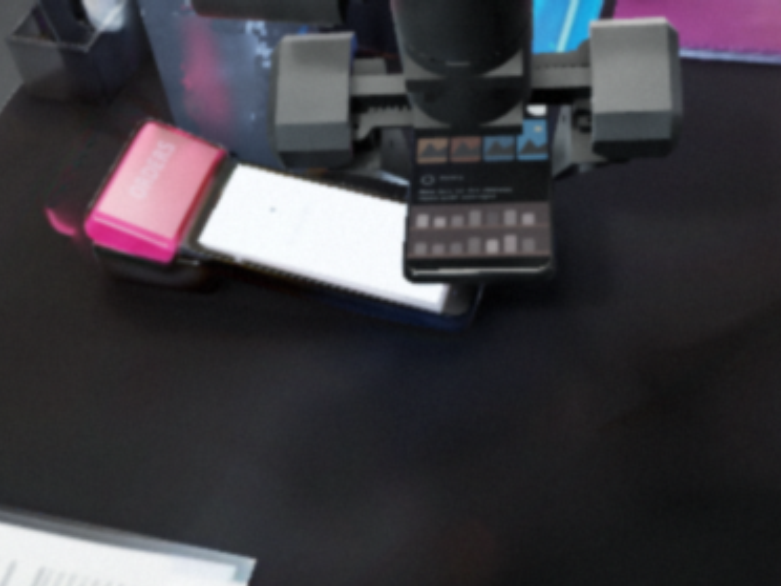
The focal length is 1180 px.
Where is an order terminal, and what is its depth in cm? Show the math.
Position in the image: (297, 227)
Opposite edges: (98, 189), (476, 308)
Apparent size = sqrt((476 - 98)**2 + (308 - 189)**2) = 396 px
True size ~ 22.5 cm
Depth = focal length * true size / apparent size = 1180 * 22.5 / 396 = 67.0 cm
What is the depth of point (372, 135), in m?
0.560
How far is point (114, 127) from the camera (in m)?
0.808
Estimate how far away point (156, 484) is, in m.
0.617
